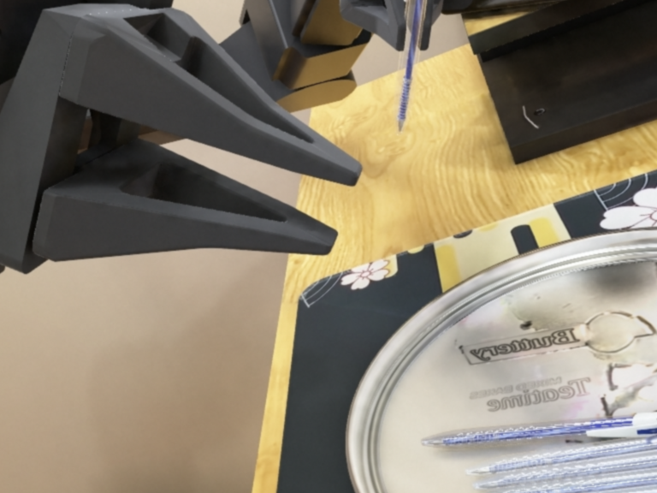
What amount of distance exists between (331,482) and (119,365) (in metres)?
0.945

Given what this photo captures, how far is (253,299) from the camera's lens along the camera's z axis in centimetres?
122.0

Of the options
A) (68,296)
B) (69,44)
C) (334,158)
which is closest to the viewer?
(69,44)

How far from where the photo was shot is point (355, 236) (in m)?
0.657

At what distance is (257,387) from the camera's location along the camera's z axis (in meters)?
1.300

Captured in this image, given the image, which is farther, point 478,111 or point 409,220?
point 478,111

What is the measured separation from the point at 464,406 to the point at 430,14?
0.202 meters

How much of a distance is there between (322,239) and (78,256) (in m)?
0.066

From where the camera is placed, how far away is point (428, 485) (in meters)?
0.385

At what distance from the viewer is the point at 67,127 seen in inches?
7.71

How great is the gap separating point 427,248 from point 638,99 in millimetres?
211

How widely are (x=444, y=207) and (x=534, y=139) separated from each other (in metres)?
0.090

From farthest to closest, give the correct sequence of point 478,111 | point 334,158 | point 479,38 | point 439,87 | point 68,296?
1. point 68,296
2. point 439,87
3. point 478,111
4. point 479,38
5. point 334,158

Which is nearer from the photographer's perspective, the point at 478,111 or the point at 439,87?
the point at 478,111

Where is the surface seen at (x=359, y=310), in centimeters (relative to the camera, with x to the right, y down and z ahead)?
(2.1, 4.4, 55.0)

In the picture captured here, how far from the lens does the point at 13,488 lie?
1431mm

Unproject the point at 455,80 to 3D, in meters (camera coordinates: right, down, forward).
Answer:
(0.144, -0.189, 0.902)

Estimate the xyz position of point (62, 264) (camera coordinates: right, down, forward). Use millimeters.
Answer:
(-418, 29, 1203)

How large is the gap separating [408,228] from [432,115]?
0.242m

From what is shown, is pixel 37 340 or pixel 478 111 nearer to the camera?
pixel 478 111

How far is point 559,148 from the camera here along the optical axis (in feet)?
2.122

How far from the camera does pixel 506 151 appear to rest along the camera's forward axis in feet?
2.253

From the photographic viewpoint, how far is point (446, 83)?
0.906m
